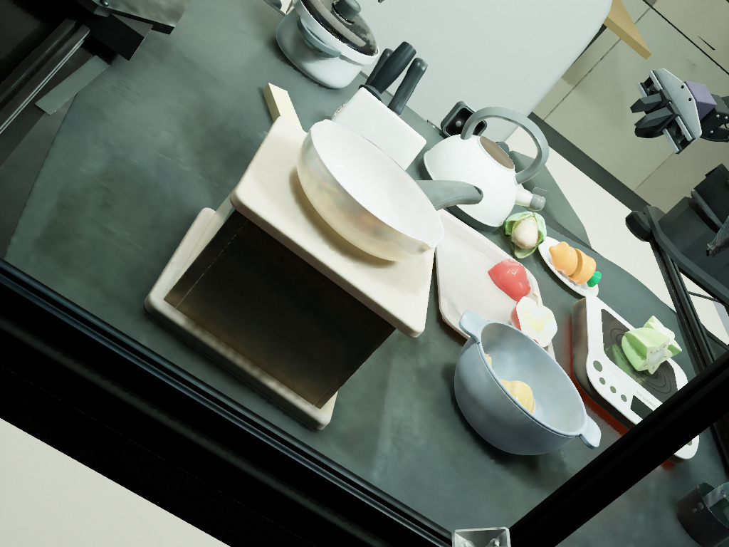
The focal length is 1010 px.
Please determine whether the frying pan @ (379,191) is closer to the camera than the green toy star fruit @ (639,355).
Yes
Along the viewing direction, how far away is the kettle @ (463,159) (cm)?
113.1 cm
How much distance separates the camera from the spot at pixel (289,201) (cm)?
65.2 cm
